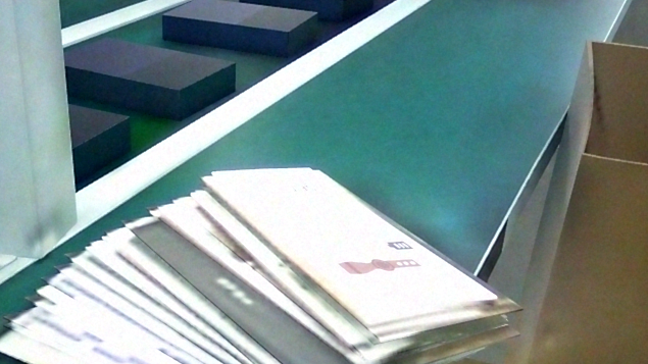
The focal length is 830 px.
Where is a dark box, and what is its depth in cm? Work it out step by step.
Location: (293, 23)
Endpoints: (162, 17), (316, 36)
Apparent size = √((316 − 162)² + (36 − 17)²) = 155 px
True size ≈ 19.9 cm
Depth = focal length × true size ÷ apparent size = 830 × 19.9 ÷ 155 = 106.6 cm
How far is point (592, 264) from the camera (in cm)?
65.5
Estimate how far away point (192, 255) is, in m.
0.524
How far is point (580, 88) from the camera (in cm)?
80.4
